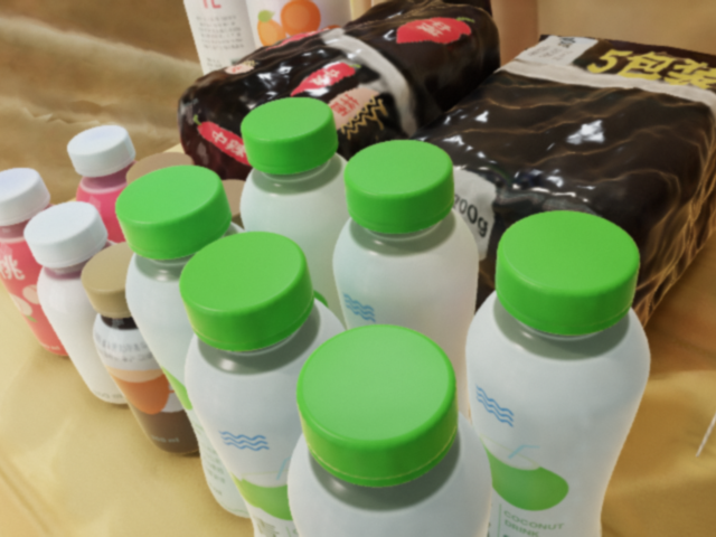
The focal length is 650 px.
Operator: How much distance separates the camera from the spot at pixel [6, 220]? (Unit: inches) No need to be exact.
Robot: 15 inches.
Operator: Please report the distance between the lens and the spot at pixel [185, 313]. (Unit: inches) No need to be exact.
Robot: 10 inches.
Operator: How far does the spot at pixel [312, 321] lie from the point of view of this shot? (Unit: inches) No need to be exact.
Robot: 9 inches.
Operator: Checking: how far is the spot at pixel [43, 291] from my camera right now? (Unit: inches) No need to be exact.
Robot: 14 inches.
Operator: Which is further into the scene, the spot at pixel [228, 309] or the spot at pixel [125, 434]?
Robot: The spot at pixel [125, 434].
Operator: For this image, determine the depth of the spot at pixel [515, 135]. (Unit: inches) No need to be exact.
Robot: 14 inches.
